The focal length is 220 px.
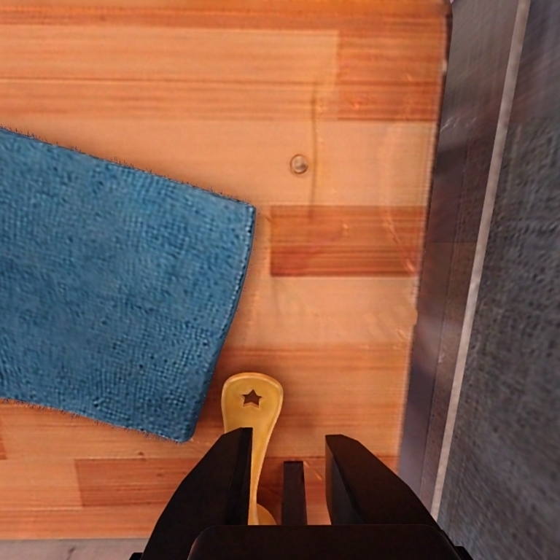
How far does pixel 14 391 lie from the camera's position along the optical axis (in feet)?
0.31

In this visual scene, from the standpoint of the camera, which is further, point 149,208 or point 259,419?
point 259,419

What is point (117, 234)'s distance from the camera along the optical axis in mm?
84

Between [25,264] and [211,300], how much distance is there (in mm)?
71

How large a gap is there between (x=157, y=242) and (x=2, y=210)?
56 millimetres

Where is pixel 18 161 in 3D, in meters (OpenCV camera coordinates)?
(-0.093, -0.042, 0.079)

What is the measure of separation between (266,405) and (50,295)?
10.0cm

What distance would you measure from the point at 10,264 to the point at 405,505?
146 mm

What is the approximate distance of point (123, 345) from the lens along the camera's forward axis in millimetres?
92

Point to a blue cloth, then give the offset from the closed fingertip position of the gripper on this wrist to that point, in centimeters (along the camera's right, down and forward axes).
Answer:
[85,257], offset (-7.7, -7.6, 0.4)

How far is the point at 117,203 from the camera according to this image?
3.22 inches

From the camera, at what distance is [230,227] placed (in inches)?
3.36

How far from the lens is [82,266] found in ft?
0.28

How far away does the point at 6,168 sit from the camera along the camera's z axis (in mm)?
79

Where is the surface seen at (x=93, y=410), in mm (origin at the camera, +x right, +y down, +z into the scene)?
(-79, 56, 95)

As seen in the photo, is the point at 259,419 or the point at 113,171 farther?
the point at 259,419

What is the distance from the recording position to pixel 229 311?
9.1 centimetres
